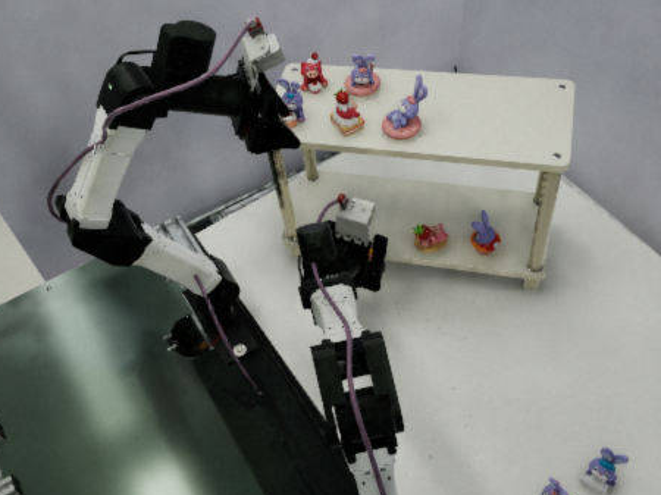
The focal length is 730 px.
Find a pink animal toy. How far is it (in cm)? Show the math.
Pixel: (428, 243)
Endpoints: (414, 239), (447, 237)
Size in the image = √((447 − 414)² + (239 − 237)²) = 33 px
Actual size ≈ 6.5 cm
Depth = focal length × actual size / size in the image = 730 × 6.5 / 33 = 143.8 cm
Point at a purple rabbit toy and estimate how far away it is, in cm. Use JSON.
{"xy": [602, 464], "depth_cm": 110.6}
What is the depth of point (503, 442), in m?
1.20
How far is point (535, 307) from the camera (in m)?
1.35
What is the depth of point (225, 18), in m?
1.34
